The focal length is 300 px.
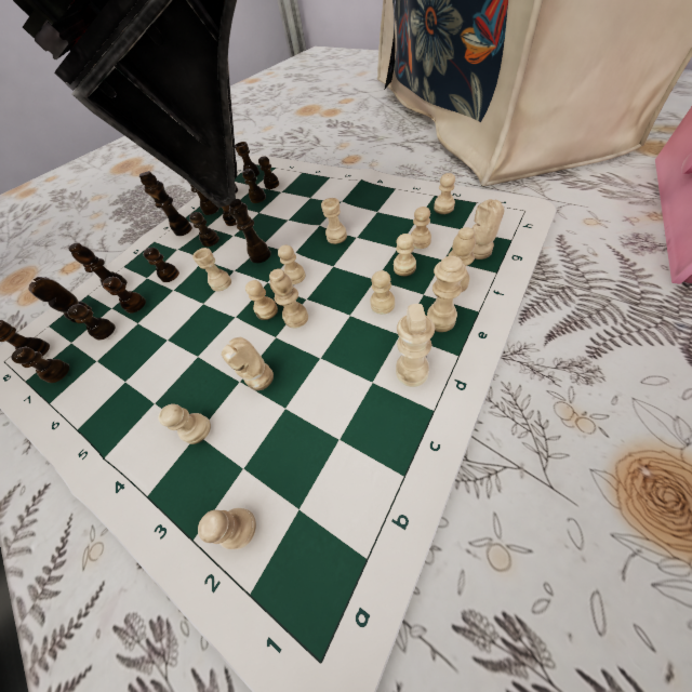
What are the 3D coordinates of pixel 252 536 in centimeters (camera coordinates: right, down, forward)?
(-4.3, 8.7, 13.6)

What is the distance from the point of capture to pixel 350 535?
0.434ft

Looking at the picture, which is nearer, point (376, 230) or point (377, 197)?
point (376, 230)

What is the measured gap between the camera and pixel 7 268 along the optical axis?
30.7 cm

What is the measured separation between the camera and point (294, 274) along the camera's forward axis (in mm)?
220

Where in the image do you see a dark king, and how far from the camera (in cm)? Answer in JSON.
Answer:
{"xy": [161, 201], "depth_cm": 26.0}

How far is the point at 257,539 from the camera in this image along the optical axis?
0.137 meters

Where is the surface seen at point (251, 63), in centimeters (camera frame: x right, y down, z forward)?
(-19.3, -57.8, 60.7)

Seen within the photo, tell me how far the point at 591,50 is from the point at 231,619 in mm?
390

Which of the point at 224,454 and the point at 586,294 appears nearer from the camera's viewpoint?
the point at 224,454

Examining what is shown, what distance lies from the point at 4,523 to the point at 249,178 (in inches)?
11.70

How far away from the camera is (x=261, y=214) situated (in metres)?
0.288

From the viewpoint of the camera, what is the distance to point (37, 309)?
0.261 meters

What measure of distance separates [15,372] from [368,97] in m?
0.502

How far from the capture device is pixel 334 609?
0.119 metres

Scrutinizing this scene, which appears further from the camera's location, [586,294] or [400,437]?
[586,294]

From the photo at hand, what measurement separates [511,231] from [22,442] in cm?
36.3

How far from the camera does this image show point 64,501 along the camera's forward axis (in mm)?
163
